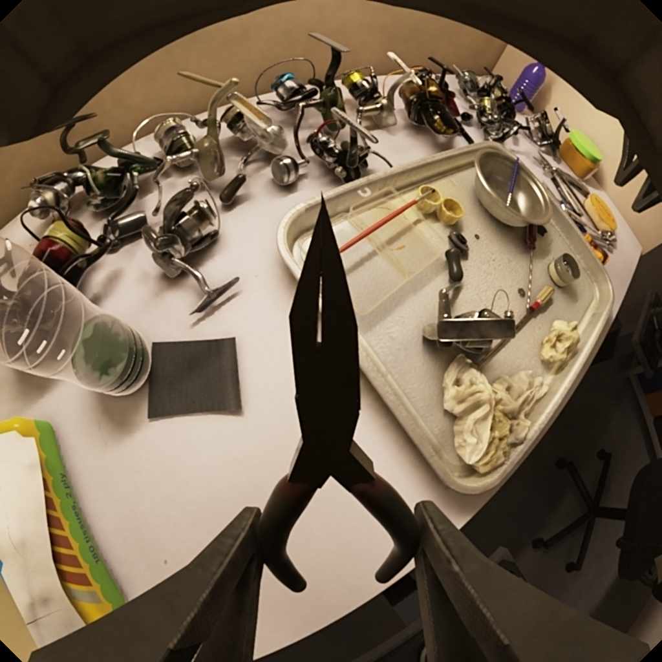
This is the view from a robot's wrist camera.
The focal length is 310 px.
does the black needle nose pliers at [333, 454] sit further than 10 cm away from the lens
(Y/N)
N
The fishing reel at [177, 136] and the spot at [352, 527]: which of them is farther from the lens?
fishing reel at [177, 136]
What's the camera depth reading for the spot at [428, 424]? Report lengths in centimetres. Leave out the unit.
26.5
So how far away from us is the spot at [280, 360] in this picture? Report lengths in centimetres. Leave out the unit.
26.4
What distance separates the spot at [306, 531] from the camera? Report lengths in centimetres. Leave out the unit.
22.3
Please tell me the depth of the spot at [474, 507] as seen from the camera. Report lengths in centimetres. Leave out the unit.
24.8
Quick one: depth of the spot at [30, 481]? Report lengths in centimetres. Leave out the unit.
13.6
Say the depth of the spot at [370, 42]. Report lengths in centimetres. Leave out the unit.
36.8
